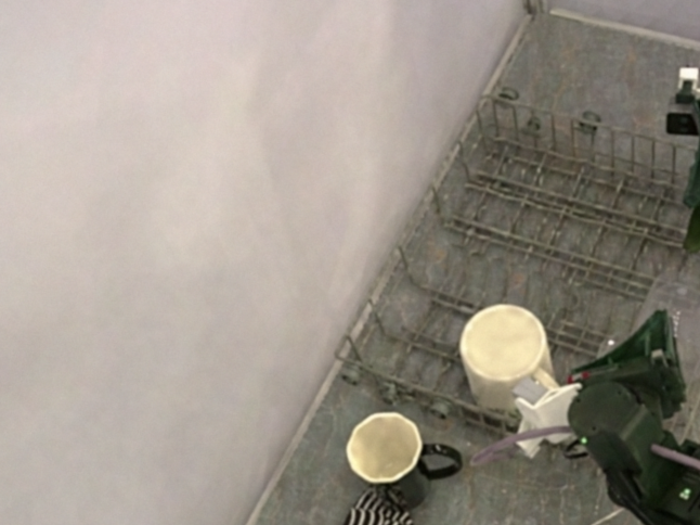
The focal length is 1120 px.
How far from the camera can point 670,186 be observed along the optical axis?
1500 millimetres

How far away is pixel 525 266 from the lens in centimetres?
151.2

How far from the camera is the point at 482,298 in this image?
1491 mm

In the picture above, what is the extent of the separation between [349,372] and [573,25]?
28.06 inches

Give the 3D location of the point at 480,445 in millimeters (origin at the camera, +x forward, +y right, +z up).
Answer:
(1383, 162, -226)

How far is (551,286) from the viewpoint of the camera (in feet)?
4.73

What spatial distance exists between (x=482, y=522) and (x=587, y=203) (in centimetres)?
47.3

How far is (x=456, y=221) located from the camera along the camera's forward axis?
157.7 centimetres

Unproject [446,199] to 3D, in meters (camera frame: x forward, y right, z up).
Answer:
(1.602, 0.139, 0.091)

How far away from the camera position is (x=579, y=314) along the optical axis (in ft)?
4.77

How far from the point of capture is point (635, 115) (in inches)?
63.49

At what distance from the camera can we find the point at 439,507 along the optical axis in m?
1.35

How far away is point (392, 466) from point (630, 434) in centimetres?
52.3

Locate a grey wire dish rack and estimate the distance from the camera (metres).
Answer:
(507, 99), 1.554 metres

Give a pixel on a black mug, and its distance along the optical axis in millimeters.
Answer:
(375, 447), 1353 millimeters
